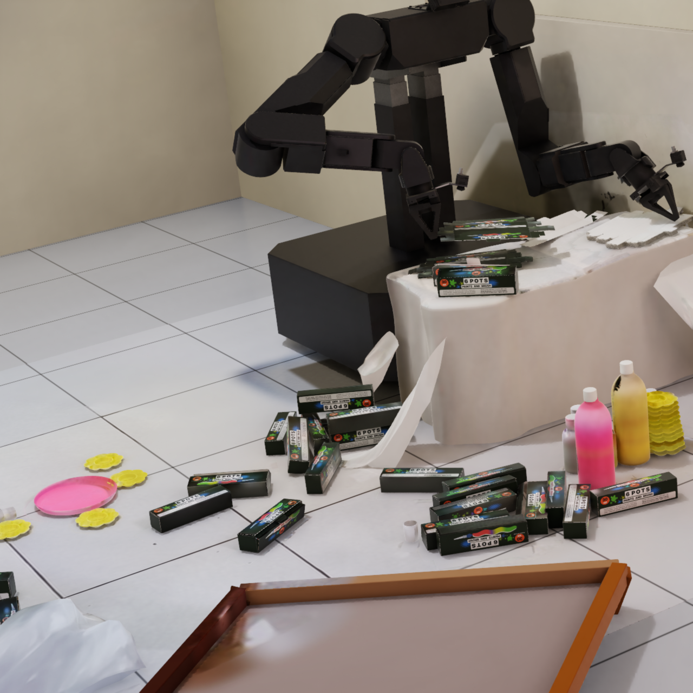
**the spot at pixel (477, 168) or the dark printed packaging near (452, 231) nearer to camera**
Comparing how far the spot at pixel (477, 168) and the dark printed packaging near (452, 231) are from the camera, the nearer is the dark printed packaging near (452, 231).

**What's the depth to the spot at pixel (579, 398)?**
As far as I can tell, the spot at pixel (579, 398) is 3.44 m from the camera.

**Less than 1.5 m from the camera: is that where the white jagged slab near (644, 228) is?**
Nope

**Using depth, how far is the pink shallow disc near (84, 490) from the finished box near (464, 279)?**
Straight-line distance, the pink shallow disc near (84, 490) to the finished box near (464, 279): 0.89 m.

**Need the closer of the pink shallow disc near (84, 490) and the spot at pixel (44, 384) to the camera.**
Of the pink shallow disc near (84, 490) and the spot at pixel (44, 384), nearest the camera position is the pink shallow disc near (84, 490).

